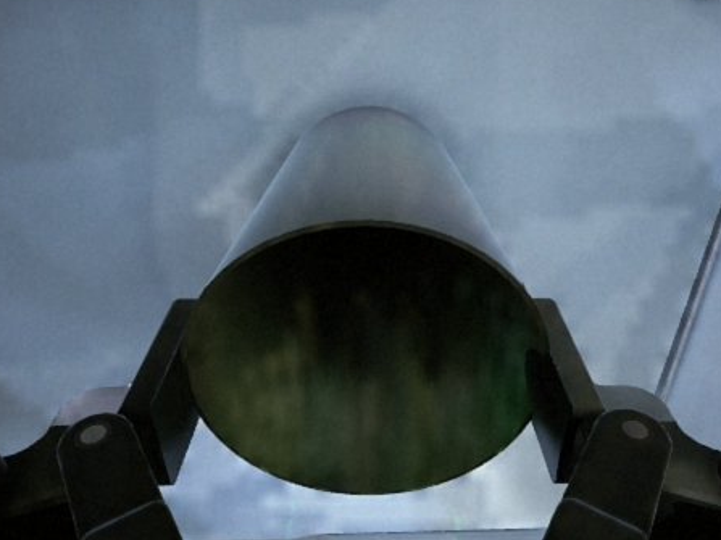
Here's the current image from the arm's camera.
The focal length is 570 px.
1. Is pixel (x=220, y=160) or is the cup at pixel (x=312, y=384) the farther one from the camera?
pixel (x=220, y=160)
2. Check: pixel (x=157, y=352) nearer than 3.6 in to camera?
no
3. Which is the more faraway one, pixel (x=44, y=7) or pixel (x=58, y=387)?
pixel (x=58, y=387)
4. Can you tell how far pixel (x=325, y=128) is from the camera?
about 6.6 in
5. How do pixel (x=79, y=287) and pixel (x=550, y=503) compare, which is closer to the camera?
pixel (x=79, y=287)
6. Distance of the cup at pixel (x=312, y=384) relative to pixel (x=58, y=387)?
about 6.2 in
